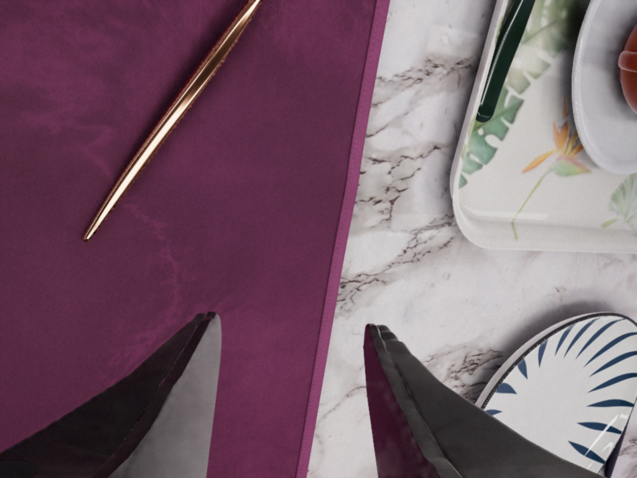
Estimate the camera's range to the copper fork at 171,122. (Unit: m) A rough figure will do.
0.26 m
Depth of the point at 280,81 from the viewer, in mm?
287 mm
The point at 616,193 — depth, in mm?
450 mm
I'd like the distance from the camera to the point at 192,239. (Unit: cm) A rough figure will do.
29 cm
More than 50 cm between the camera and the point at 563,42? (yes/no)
no
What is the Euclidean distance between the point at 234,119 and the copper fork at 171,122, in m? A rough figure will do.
0.03 m
